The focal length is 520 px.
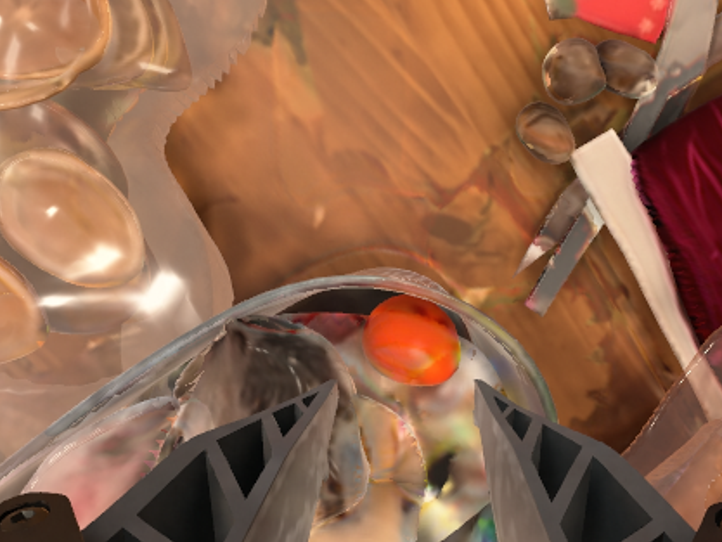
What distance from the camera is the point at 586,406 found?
0.752ft

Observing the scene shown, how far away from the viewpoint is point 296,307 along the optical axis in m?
0.229

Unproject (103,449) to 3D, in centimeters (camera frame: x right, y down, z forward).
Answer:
(-6.6, 4.6, 14.5)

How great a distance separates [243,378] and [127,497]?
0.257 feet

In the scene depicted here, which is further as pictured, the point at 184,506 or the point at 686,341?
the point at 686,341

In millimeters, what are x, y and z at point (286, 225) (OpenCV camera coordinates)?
(-30, -19, 223)

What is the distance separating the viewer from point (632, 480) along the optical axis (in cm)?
6.7

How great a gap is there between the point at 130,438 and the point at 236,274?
0.094 meters

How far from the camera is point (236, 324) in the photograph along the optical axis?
14.0 cm

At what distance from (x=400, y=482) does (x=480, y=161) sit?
12.5 cm

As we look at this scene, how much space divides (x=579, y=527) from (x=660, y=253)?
0.151 m

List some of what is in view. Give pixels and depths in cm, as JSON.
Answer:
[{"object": "small orange ball", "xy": [409, 340], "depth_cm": 15.0}]

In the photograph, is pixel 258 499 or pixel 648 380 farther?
pixel 648 380

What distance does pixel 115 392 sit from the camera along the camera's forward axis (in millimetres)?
147

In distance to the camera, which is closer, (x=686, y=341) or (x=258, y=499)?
(x=258, y=499)

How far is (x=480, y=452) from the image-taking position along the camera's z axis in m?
0.162

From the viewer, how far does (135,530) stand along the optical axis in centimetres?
6.6

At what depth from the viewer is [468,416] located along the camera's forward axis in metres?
0.159
